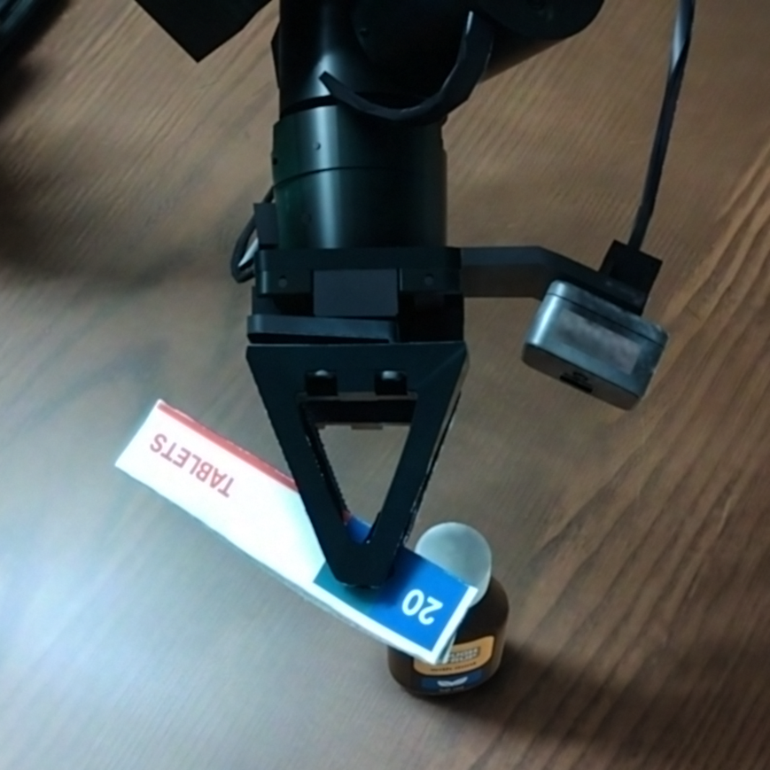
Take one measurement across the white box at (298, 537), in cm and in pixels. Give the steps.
Actual size ~ 11.7 cm
Edges: (133, 439), (456, 632)
Apparent size = sqrt((456 - 133)**2 + (632 - 439)**2) = 376 px
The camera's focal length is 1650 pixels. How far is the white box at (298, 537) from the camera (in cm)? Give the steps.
Depth = focal length * actual size / apparent size = 1650 * 11.7 / 376 = 51.3 cm
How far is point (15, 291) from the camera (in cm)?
84.5
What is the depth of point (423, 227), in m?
0.528
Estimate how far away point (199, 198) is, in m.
0.870
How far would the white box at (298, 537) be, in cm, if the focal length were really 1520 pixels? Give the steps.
Depth = focal length * actual size / apparent size = 1520 * 11.7 / 376 = 47.3 cm
